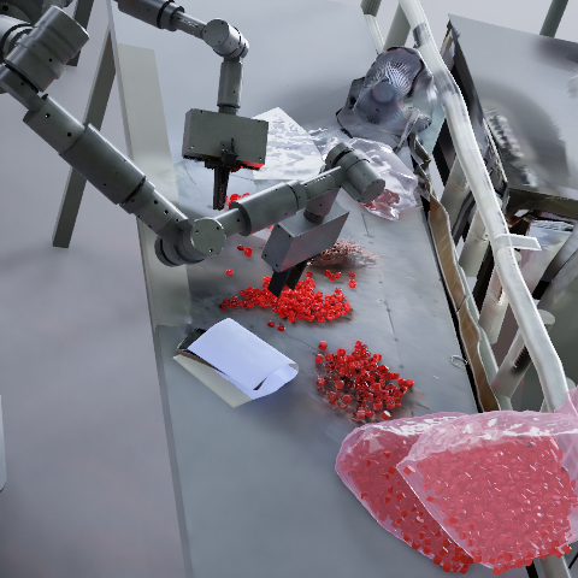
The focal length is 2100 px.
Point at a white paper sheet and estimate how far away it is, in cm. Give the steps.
Pixel: (236, 344)
Edge pixels: (202, 334), (273, 392)
Size in the image = √((273 - 202)² + (392 - 334)²) = 92 px
Real size ≈ 15.4 cm
Distance = focal length · real size / size in the image = 2100 · 15.4 / 92 = 351.5 cm
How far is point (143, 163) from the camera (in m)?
4.005
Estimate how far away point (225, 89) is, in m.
3.868
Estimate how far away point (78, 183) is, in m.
4.937
